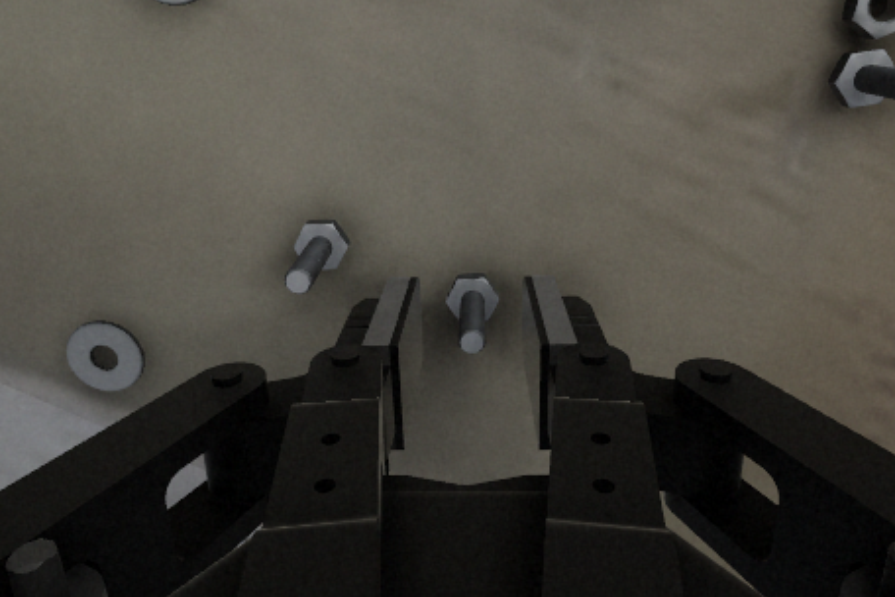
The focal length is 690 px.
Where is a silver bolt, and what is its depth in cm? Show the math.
Location: (328, 238)
Edge pixels: (294, 247), (337, 268)
Size in the image = √((337 - 294)² + (268 - 247)²) = 48 px
Actual size ≈ 1.1 cm
Depth = focal length · actual size / size in the image = 690 · 1.1 / 48 = 15.8 cm
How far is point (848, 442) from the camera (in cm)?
9.0
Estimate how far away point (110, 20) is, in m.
0.154
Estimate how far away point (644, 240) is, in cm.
16.7
